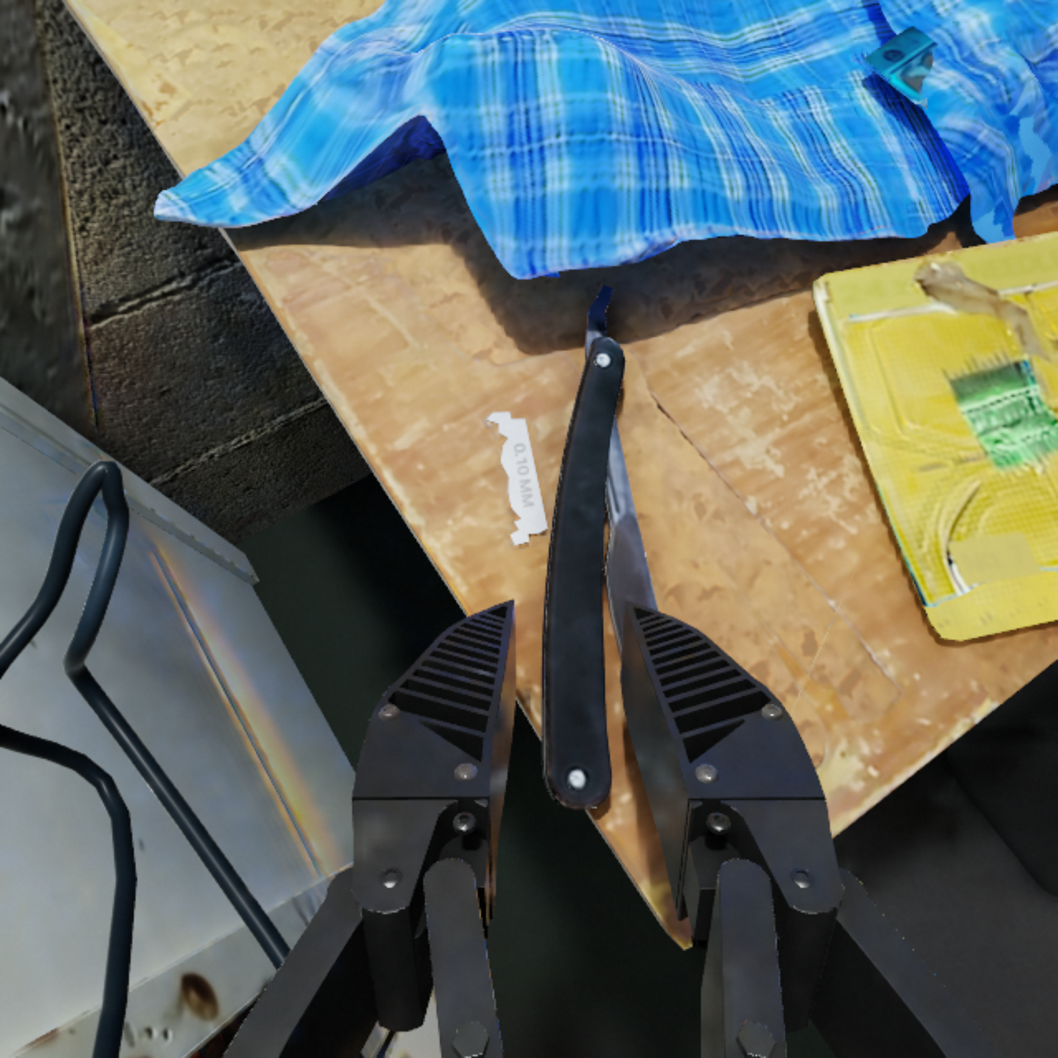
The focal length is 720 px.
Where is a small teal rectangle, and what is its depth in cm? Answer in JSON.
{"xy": [916, 61], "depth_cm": 25.2}
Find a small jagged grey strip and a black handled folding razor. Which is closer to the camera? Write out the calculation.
Small jagged grey strip: pixel (528, 513), depth ≈ 22.4 cm
Black handled folding razor: pixel (586, 769), depth ≈ 19.2 cm
Comparison: 19.2 < 22.4
Answer: black handled folding razor
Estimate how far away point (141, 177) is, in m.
0.409
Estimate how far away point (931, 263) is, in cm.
23.8
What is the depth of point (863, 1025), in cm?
9.7
